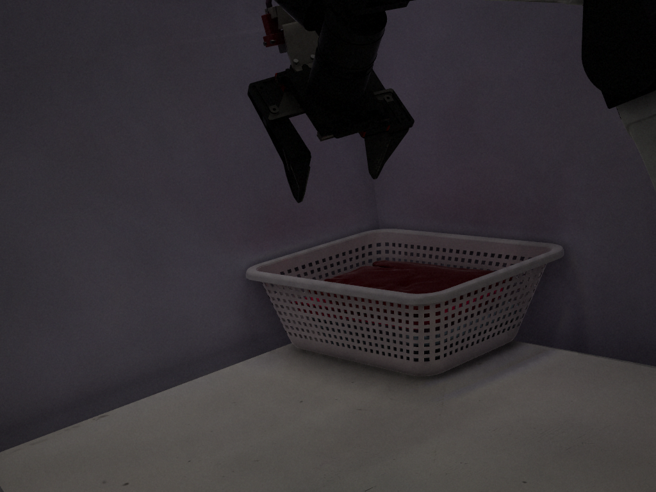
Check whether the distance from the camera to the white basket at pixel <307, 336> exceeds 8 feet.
no
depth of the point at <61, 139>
4 feet
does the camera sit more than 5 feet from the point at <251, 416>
no
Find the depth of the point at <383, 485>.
4 feet
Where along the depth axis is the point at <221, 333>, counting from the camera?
5 feet
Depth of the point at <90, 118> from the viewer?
4 feet
